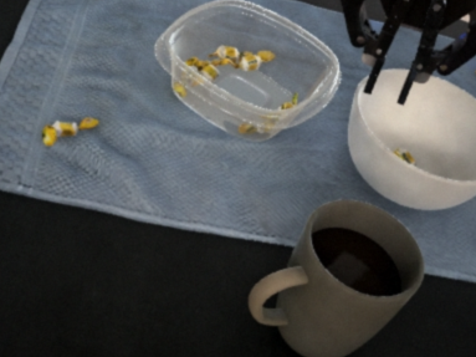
How wide is the grey mug from the gripper's point of view?
=> It measures about 0.082 m.
Kindly provide the distance between the grey mug @ (327, 294) and the clear plastic container @ (221, 20).
=> Estimated: 0.386 m.
Compute the real length of the grey mug.
=> Estimated 0.127 m.
How far away from the viewer does the clear plastic container sit?
=> Somewhere near 0.739 m.
